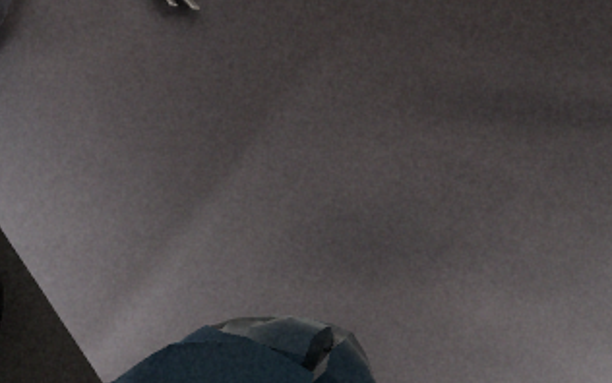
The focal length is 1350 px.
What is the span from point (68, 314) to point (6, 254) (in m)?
0.230

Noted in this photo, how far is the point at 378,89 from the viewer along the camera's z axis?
546mm

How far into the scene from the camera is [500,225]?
501mm

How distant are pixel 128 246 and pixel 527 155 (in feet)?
0.514

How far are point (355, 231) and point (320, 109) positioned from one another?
6.3 cm

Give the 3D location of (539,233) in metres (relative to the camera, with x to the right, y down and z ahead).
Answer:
(0.086, 0.015, 0.498)

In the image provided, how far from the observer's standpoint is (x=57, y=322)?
0.239 meters

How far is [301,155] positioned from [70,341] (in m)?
0.294

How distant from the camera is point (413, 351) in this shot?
466 mm

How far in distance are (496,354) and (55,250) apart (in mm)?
163

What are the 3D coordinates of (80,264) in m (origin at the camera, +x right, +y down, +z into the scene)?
(-0.081, 0.026, 0.491)

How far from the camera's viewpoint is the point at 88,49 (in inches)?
22.14

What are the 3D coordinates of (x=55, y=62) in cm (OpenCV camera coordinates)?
(-10.3, -5.3, 55.7)

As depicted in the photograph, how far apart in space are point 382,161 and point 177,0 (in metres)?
0.126

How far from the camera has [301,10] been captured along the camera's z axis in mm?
576

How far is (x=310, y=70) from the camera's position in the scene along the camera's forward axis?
55.3 cm

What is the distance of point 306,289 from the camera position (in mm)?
483

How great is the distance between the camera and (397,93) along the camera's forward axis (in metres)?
0.544
